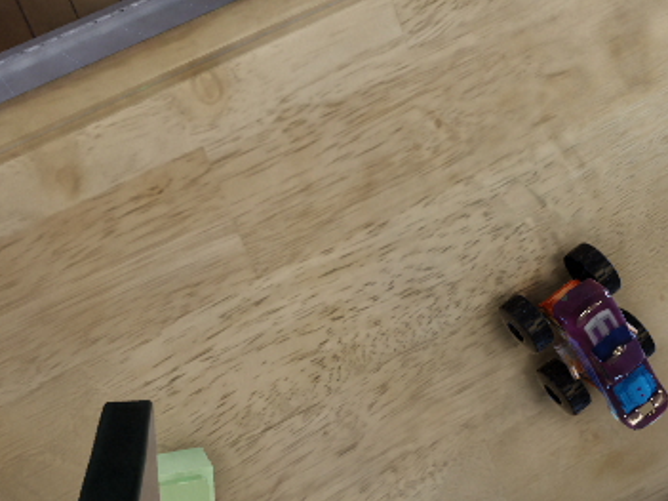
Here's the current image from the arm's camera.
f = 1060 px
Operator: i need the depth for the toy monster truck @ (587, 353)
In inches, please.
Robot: 18.6 in
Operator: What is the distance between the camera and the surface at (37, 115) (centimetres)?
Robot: 40.6 cm
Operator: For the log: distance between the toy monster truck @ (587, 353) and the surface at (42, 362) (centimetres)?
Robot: 23.5 cm
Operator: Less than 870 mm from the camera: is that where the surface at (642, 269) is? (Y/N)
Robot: Y
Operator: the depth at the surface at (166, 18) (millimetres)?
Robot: 783 mm
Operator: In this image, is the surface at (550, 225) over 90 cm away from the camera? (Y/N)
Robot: N
